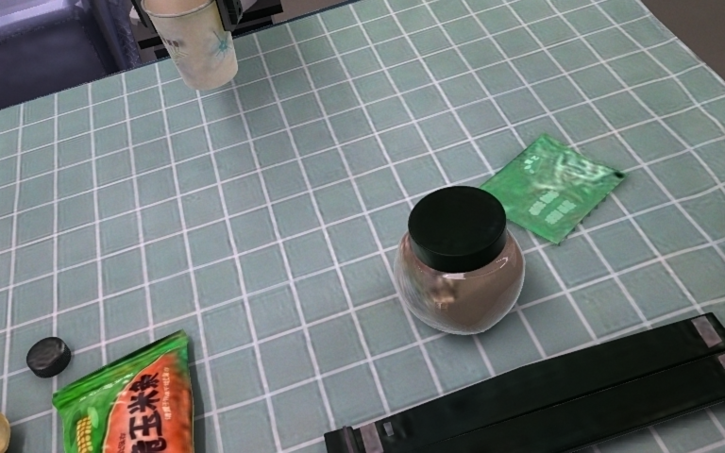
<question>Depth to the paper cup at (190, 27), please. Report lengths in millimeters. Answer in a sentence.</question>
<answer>The paper cup at (190, 27) sits about 658 mm away.</answer>
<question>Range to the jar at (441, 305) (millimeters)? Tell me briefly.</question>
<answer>About 521 mm from the camera.</answer>
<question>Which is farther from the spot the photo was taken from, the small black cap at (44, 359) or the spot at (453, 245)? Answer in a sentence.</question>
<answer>The small black cap at (44, 359) lies farther out.</answer>
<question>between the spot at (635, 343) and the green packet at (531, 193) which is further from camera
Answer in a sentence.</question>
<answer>The farther one is the green packet at (531, 193).</answer>
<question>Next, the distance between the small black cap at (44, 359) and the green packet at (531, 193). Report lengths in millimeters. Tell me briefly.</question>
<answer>approx 400 mm</answer>
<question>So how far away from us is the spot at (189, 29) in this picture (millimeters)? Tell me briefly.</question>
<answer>Around 659 mm.</answer>
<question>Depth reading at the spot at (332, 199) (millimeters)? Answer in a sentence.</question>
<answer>It's about 685 mm away.</answer>
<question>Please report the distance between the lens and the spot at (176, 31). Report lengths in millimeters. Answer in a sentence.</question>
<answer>The camera is 661 mm from the spot at (176, 31).</answer>
